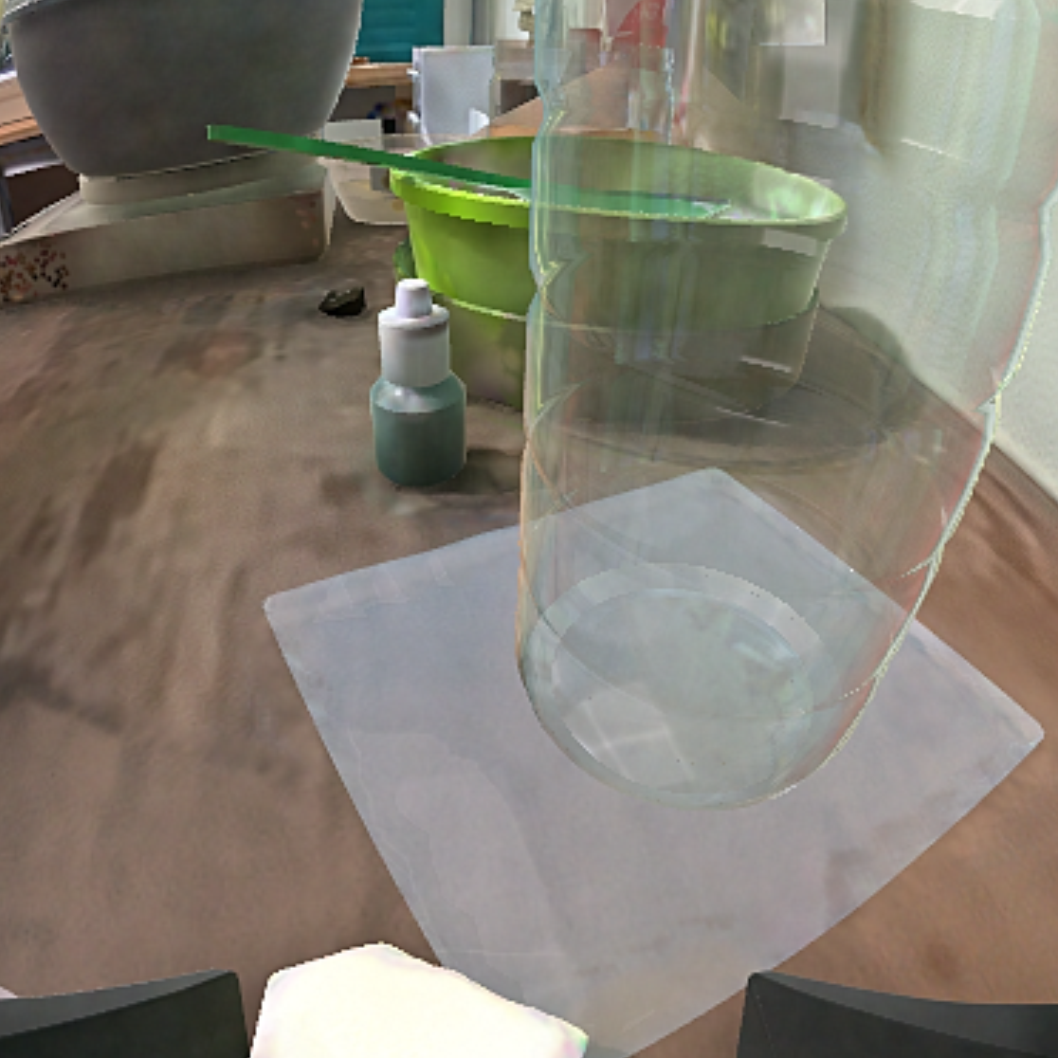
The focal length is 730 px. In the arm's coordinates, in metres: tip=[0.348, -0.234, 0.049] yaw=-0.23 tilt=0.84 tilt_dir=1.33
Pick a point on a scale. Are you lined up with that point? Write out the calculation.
Scale: at (228, 226)
Spot straight below the gripper: (492, 1049)
Offset right in the image: about -0.129 m
Offset up in the image: about 0.321 m
Image right, in the arm's axes = (cos(yaw), sin(yaw)) = (cos(-0.23), sin(-0.23)) = (0.974, -0.228)
Image up, in the arm's axes = (-sin(yaw), cos(yaw)) = (0.228, 0.974)
Move = offset right * image right + offset up * image up = -0.129 * (0.974, -0.228) + 0.321 * (0.228, 0.974) = (-0.052, 0.342) m
Target = tip + move = (0.348, -0.234) + (-0.052, 0.342) = (0.296, 0.108) m
Distance to move = sqrt((-0.052)^2 + 0.342^2) = 0.346 m
Lined up (within 0.02 m)? 0.346 >= 0.02, so no
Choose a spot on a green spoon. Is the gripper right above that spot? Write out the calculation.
Green spoon: at (482, 180)
Spot straight below the gripper: (492, 1049)
Offset right in the image: about -0.003 m
Offset up in the image: about 0.212 m
Image right, in the arm's axes = (cos(yaw), sin(yaw)) = (cos(-0.23), sin(-0.23)) = (0.974, -0.228)
Image up, in the arm's axes = (-sin(yaw), cos(yaw)) = (0.228, 0.974)
Move = offset right * image right + offset up * image up = -0.003 * (0.974, -0.228) + 0.212 * (0.228, 0.974) = (0.045, 0.207) m
Target = tip + move = (0.348, -0.234) + (0.045, 0.207) = (0.393, -0.027) m
Distance to move = sqrt(0.045^2 + 0.207^2) = 0.212 m
Lined up (within 0.02 m)? 0.212 >= 0.02, so no
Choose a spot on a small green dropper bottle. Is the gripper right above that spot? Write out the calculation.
Small green dropper bottle: at (430, 445)
Spot straight below the gripper: (492, 1049)
Offset right in the image: about -0.015 m
Offset up in the image: about 0.132 m
Image right, in the arm's axes = (cos(yaw), sin(yaw)) = (cos(-0.23), sin(-0.23)) = (0.974, -0.228)
Image up, in the arm's axes = (-sin(yaw), cos(yaw)) = (0.228, 0.974)
Move = offset right * image right + offset up * image up = -0.015 * (0.974, -0.228) + 0.132 * (0.228, 0.974) = (0.015, 0.132) m
Target = tip + move = (0.348, -0.234) + (0.015, 0.132) = (0.363, -0.102) m
Distance to move = sqrt(0.015^2 + 0.132^2) = 0.133 m
Lined up (within 0.02 m)? 0.133 >= 0.02, so no
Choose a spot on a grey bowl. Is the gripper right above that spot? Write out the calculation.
Grey bowl: at (274, 44)
Spot straight below the gripper: (492, 1049)
Offset right in the image: about -0.097 m
Offset up in the image: about 0.316 m
Image right, in the arm's axes = (cos(yaw), sin(yaw)) = (cos(-0.23), sin(-0.23)) = (0.974, -0.228)
Image up, in the arm's axes = (-sin(yaw), cos(yaw)) = (0.228, 0.974)
Move = offset right * image right + offset up * image up = -0.097 * (0.974, -0.228) + 0.316 * (0.228, 0.974) = (-0.022, 0.330) m
Target = tip + move = (0.348, -0.234) + (-0.022, 0.330) = (0.326, 0.096) m
Distance to move = sqrt((-0.022)^2 + 0.330^2) = 0.331 m
Lined up (within 0.02 m)? 0.331 >= 0.02, so no
